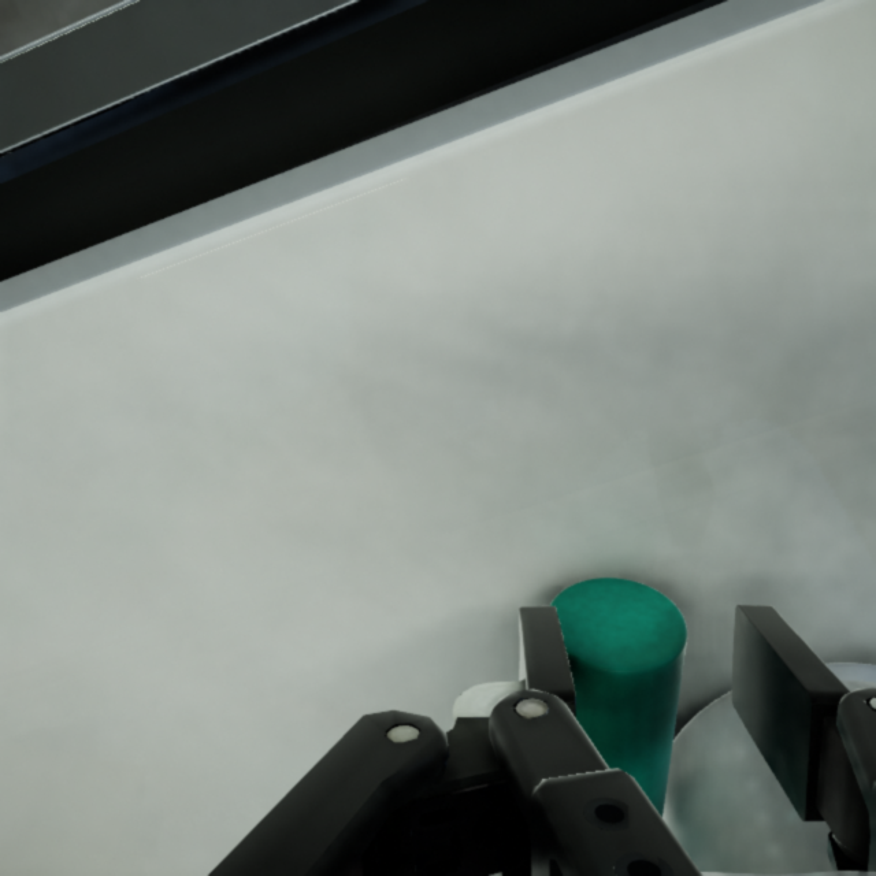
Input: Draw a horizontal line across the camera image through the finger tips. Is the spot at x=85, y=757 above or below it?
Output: below
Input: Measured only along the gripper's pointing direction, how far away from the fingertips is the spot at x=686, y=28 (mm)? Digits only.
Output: 9
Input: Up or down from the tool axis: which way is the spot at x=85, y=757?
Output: down
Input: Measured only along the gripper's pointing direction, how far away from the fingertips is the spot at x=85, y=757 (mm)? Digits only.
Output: 35
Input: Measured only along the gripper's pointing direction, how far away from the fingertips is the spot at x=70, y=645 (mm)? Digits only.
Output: 23
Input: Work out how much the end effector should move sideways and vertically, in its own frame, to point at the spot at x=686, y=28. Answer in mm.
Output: 5 to the right / 117 up
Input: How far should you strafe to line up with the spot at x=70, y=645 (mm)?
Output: 127 to the left
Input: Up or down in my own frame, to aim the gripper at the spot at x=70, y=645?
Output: down
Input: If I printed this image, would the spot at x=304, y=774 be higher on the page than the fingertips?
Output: no
